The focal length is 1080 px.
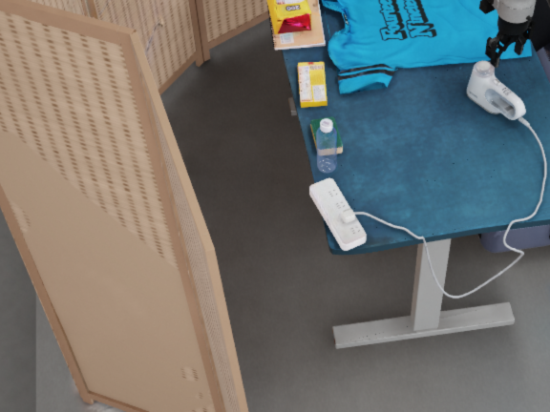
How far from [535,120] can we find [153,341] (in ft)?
3.878

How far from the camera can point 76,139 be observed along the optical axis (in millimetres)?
2228

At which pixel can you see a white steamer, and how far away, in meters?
[480,81], 2.903 meters

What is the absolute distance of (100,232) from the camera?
2493 mm

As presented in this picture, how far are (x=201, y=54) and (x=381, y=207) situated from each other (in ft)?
5.353

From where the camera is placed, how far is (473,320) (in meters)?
3.433

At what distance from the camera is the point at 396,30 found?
3137mm

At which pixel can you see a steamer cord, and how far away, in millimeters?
[523,122], 2854 millimeters

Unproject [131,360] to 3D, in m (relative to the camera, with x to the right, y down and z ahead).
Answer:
(-0.401, 0.430, 3.002)

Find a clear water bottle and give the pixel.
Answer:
(324,165)

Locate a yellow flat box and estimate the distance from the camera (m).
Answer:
[308, 83], 3.002 m

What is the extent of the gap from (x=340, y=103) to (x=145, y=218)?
2.731 feet

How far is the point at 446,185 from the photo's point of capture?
9.166ft

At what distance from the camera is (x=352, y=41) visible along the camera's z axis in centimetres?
309.4

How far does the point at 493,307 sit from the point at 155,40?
4.942 ft

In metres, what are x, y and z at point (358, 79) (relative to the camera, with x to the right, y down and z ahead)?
(0.232, -0.352, 3.006)

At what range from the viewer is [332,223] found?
2.704 m

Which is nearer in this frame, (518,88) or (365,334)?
(518,88)

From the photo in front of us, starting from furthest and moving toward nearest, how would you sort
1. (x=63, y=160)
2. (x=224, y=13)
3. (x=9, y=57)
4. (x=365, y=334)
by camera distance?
(x=224, y=13), (x=365, y=334), (x=63, y=160), (x=9, y=57)

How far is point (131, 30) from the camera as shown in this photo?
1902 millimetres

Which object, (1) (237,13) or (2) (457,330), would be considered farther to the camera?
(1) (237,13)

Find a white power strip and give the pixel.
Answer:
(331, 213)
